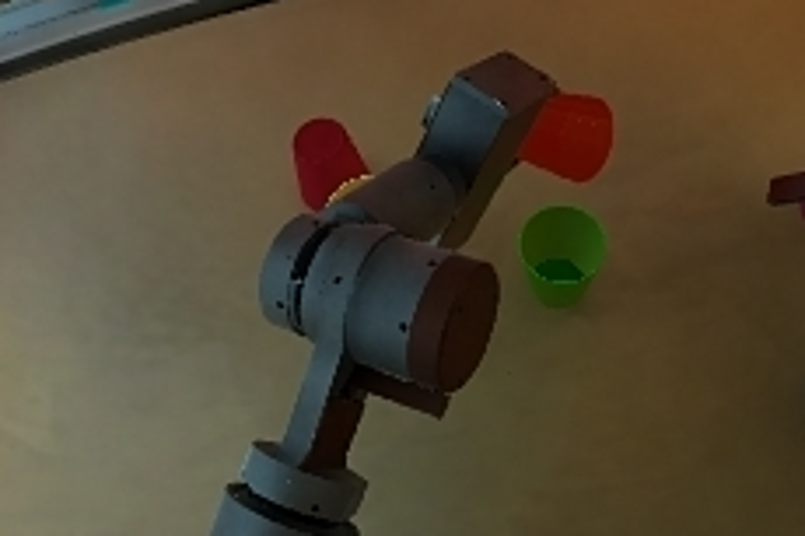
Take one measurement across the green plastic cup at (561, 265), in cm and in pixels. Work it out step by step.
Real size ≈ 9.0 cm
Endpoints: (561, 207), (561, 307)
Size in pixels = 307 − 207 = 100 px
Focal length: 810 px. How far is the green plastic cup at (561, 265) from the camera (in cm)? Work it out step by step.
Depth = focal length × real size ÷ size in pixels = 810 × 9.0 ÷ 100 = 72.9 cm
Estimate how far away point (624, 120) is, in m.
0.82
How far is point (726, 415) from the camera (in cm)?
67.2
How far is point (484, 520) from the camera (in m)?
0.67
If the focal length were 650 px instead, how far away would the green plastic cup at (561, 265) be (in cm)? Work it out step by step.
Depth = focal length × real size ÷ size in pixels = 650 × 9.0 ÷ 100 = 58.5 cm
